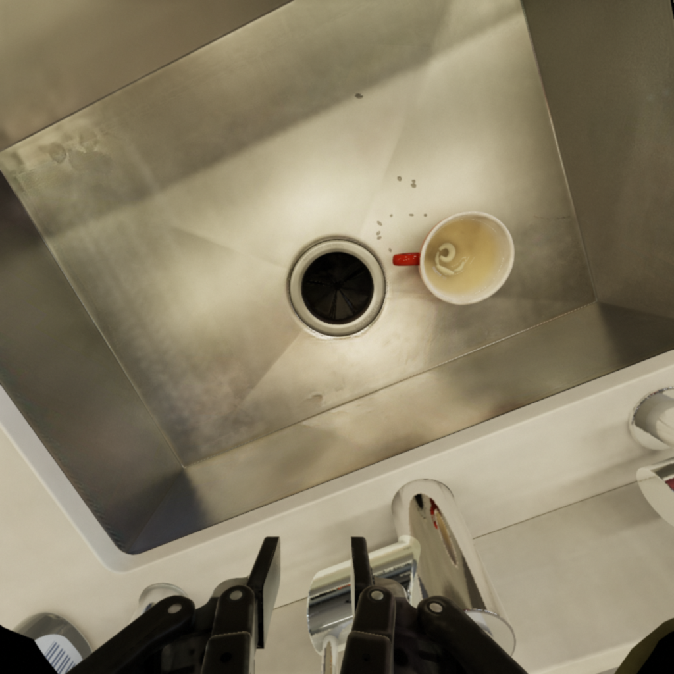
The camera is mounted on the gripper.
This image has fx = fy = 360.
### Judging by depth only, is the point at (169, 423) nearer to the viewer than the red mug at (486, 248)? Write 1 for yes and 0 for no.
0

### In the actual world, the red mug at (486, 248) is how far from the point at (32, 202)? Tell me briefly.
The straight-line distance between the red mug at (486, 248) and the point at (32, 202) is 49.3 centimetres.

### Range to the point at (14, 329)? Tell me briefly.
The distance from the camera to the point at (14, 329) is 32.9 centimetres.

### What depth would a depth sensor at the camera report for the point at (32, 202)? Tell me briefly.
In camera coordinates, the point at (32, 202) has a depth of 39.6 centimetres.

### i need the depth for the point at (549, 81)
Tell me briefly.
From the viewpoint of this photo, the point at (549, 81) is 36.3 centimetres away.

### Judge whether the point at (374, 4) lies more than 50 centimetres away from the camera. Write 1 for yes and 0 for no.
0

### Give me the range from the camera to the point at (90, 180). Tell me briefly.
In this image, the depth of the point at (90, 180) is roughly 39.4 centimetres.

